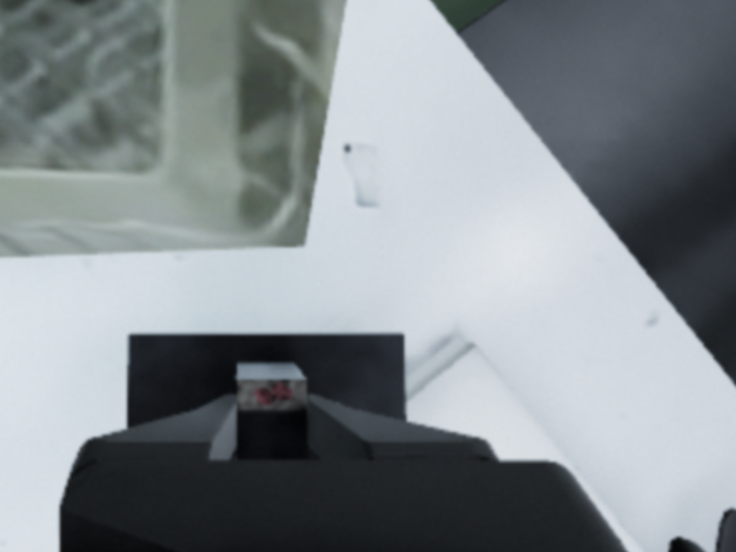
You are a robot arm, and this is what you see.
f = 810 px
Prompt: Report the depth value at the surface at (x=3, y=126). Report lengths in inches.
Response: roughly 5.7 in

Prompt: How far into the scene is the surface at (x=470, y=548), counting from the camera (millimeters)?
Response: roughly 102 mm

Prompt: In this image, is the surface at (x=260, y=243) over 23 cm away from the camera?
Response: no

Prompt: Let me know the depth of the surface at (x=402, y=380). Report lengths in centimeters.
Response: roughly 22.3 cm

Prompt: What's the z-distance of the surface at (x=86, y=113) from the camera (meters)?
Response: roughly 0.149 m

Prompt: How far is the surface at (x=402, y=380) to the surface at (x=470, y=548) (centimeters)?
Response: roughly 12.2 cm

